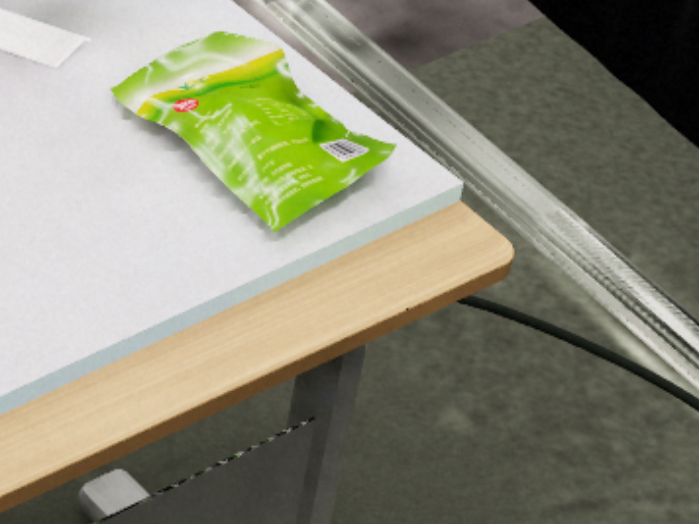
[request] In this picture, how far from the camera is the green plastic food bag @ (262, 104)?
[reply] 2.29 metres
[request] Please tell me whether the spot at (542, 273) or the spot at (391, 154) is farther from the camera.
[reply] the spot at (542, 273)
[request] What's the 3D distance the green plastic food bag @ (262, 104) to the spot at (391, 154)?
[reply] 0.12 metres
